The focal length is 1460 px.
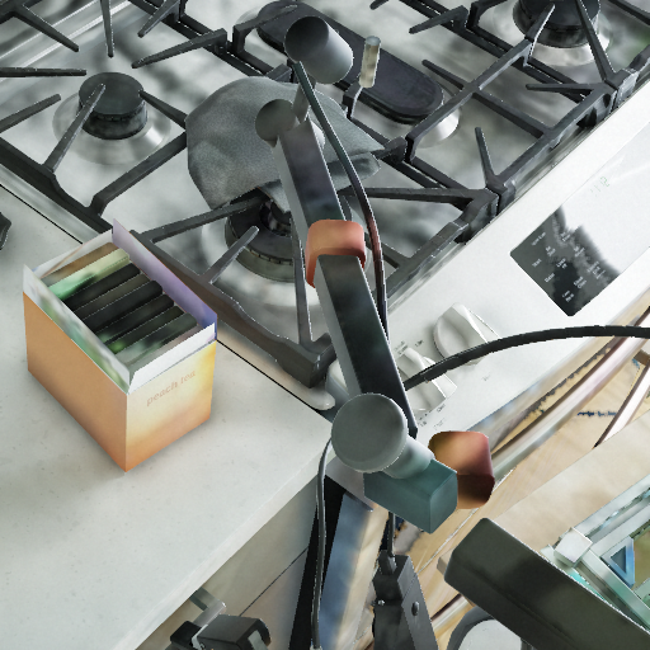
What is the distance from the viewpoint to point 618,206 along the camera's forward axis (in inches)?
56.39

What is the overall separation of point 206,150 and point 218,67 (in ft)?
0.79

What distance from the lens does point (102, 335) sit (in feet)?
3.67

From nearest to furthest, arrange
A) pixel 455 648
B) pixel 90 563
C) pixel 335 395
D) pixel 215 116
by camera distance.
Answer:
pixel 455 648, pixel 90 563, pixel 335 395, pixel 215 116

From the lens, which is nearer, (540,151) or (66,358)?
(66,358)

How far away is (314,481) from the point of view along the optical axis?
4.245 ft

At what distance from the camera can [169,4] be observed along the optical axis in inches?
58.82

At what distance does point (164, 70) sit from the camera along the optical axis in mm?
1540

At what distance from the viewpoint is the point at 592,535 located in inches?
53.11

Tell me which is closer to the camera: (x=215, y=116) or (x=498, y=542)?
(x=498, y=542)

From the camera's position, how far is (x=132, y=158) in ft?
4.75

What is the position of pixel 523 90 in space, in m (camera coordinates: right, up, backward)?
(0.215, 0.253, -1.585)

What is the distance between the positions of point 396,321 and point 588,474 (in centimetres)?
29.1

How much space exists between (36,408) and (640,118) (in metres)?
0.69

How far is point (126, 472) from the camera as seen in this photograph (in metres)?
1.17

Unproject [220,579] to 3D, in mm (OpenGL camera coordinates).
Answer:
(-88, -214, -1233)

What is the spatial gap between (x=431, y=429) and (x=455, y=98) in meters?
0.38
